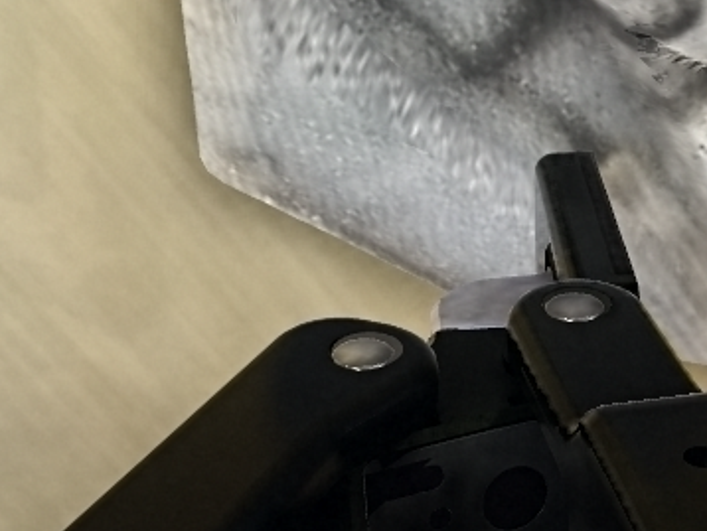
What's the camera's distance to pixel [342, 324]? 12.4 cm
How far away from the viewer does pixel [555, 427] sit? 10.9 cm
Pixel [459, 445] is how far from the camera? 11.9 cm
What's the depth of pixel [68, 202] in this frame? 27.1 cm
Where along the depth axis is pixel [453, 66], counting from the camera? 25.3 cm
What's the z-distance of pixel [704, 346] from the camera? 27.1 cm
Find the distance between pixel [68, 202] and pixel [555, 427]. 17.6 cm
